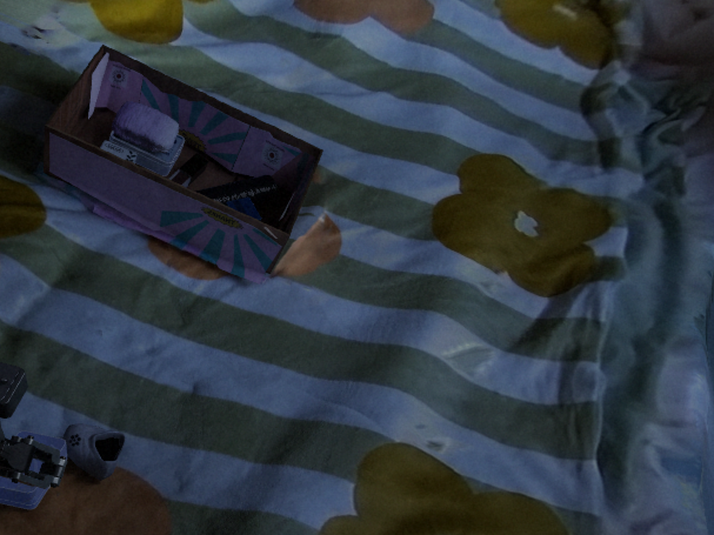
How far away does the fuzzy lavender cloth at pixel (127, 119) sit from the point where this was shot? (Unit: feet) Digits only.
4.2
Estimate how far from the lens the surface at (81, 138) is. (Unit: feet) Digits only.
4.2
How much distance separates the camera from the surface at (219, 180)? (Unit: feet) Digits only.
4.4
